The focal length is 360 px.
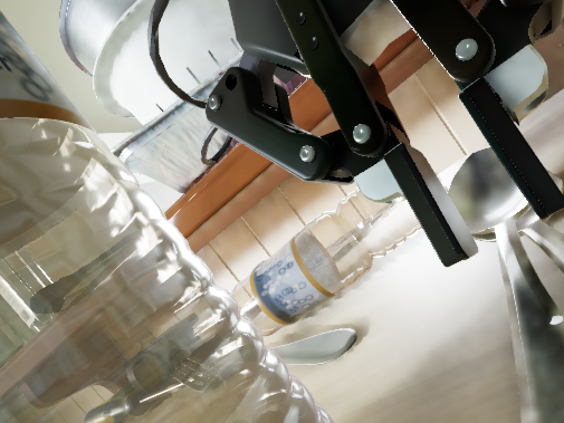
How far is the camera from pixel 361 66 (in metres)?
0.117

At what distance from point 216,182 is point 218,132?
2.04 inches

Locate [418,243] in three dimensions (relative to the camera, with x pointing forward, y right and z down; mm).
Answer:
(224, 91, 22)

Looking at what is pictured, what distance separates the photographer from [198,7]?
1.374 ft

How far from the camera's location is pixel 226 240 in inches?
24.80

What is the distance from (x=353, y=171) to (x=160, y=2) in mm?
137

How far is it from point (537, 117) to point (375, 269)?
231 millimetres

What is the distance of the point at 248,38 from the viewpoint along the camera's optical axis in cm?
13.7

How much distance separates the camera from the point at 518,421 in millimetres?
64

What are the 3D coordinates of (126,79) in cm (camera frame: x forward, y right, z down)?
(45.2, -16.6, -14.3)

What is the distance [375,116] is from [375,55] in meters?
0.034

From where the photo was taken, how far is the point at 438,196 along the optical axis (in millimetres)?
101

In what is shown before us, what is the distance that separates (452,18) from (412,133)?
0.416 m

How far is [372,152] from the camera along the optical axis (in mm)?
105

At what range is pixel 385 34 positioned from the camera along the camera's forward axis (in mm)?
119

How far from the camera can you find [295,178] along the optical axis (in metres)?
0.557

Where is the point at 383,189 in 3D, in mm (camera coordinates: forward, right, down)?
(107, 32, -6)

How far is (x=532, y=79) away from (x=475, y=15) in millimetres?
263
